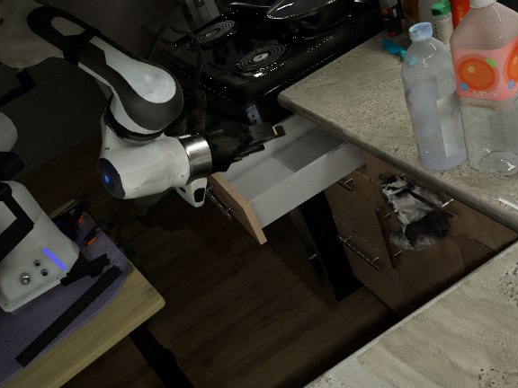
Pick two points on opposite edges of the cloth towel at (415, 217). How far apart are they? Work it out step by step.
Real size: about 14.6 cm
Opposite edges: (407, 179), (423, 250)
Apparent size = sqrt((423 - 407)^2 + (250 - 179)^2) = 73 px
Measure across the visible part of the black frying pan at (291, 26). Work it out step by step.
Real size: about 22.0 cm
Opposite edges: (276, 28), (351, 8)
Apparent size = sqrt((351 - 276)^2 + (28 - 8)^2) = 78 px
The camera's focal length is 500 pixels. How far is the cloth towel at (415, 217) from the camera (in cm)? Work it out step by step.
Distance = focal length * real size / apparent size = 500 * 14.6 / 73 = 100.0 cm
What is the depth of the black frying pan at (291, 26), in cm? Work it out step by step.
Distance = focal length * real size / apparent size = 500 * 22.0 / 78 = 141.0 cm
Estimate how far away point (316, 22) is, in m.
1.408
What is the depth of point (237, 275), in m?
2.155
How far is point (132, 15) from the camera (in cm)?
264.6
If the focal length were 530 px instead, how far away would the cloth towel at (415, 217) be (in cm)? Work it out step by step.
Distance = focal length * real size / apparent size = 530 * 14.6 / 73 = 106.0 cm
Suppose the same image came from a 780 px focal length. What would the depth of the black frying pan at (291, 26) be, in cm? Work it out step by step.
Distance = focal length * real size / apparent size = 780 * 22.0 / 78 = 220.0 cm
